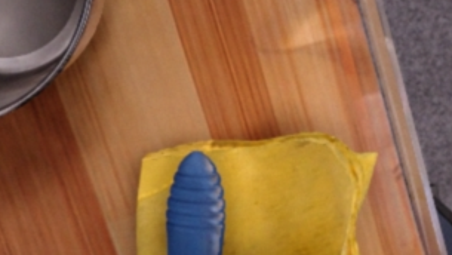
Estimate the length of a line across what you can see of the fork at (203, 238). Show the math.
Real size ≈ 2.4 cm
Endpoints: (167, 238), (223, 238)
Size in pixels = 223 - 167 = 56 px
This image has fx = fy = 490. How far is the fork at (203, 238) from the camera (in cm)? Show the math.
Depth = focal length * real size / size in pixels = 490 * 2.4 / 56 = 21.0 cm
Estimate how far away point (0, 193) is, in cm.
22.9
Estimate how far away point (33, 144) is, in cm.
22.5
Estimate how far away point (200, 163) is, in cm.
20.3
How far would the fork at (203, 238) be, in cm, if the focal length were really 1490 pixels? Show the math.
Depth = focal length * real size / size in pixels = 1490 * 2.4 / 56 = 63.9 cm
